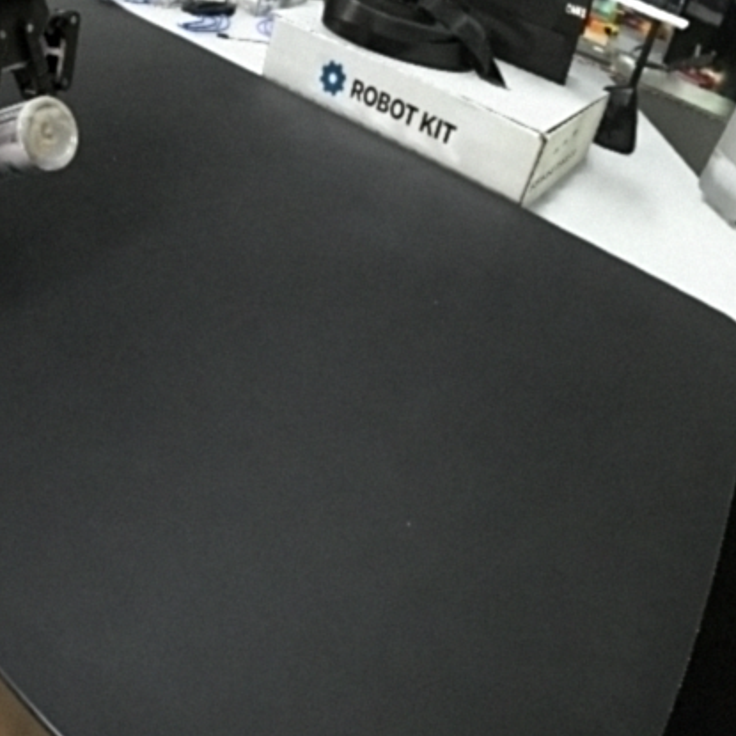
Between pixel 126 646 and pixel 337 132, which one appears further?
pixel 337 132

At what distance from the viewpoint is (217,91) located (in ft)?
2.61

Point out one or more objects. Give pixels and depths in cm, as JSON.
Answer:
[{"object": "white bottle", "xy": [48, 125], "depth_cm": 39.6}]

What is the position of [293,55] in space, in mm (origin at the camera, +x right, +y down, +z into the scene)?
(-100, -415, 844)

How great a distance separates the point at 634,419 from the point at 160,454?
35.7 cm

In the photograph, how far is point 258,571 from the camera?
0.36 m

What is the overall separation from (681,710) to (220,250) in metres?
1.00

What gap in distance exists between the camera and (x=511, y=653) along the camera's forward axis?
0.36 metres

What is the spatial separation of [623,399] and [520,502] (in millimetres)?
161

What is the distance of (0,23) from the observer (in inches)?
14.01

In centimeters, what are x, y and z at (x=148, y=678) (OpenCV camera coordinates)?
(-9.8, 15.5, 29.9)

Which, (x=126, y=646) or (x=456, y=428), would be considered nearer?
(x=126, y=646)

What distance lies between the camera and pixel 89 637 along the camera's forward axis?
30.4 cm

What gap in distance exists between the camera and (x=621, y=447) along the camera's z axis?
0.50m

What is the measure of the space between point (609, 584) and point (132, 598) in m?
0.28

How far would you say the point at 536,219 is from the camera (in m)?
0.75

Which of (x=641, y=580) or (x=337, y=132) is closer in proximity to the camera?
(x=641, y=580)

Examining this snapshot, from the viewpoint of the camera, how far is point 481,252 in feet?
2.18
